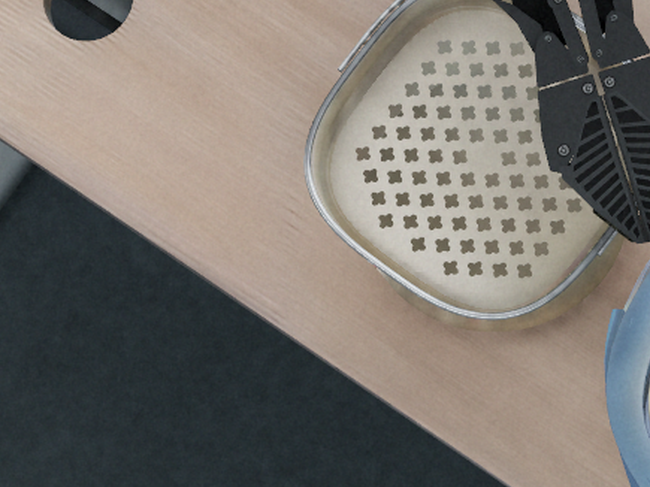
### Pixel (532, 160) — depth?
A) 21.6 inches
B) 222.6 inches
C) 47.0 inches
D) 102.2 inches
C

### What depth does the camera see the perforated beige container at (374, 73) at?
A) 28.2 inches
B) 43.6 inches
B

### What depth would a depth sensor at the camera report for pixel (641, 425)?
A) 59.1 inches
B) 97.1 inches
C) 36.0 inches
C

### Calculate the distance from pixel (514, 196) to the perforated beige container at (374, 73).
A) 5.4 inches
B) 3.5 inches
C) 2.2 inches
B

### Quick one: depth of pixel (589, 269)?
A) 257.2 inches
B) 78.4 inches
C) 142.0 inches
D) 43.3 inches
D

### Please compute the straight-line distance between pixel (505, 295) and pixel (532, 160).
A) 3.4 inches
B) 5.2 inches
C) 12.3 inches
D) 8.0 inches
B

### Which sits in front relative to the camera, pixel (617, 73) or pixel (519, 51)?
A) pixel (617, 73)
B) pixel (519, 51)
A

